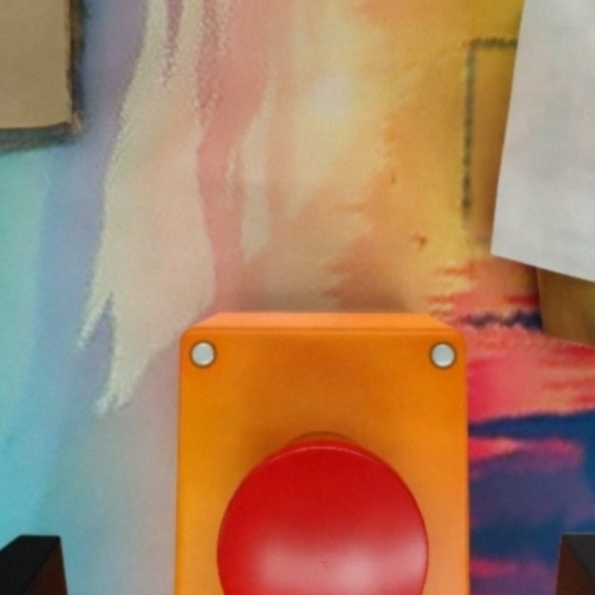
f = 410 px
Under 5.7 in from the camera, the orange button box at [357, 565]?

yes

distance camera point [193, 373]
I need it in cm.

10.3 cm from the camera.

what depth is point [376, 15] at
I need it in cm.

I'd say 15.3 cm.

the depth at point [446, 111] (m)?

It's 0.154 m away.

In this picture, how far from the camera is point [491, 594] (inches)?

Somewhere near 6.6 in.

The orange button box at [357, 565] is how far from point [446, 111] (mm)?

About 153 mm, straight-line.

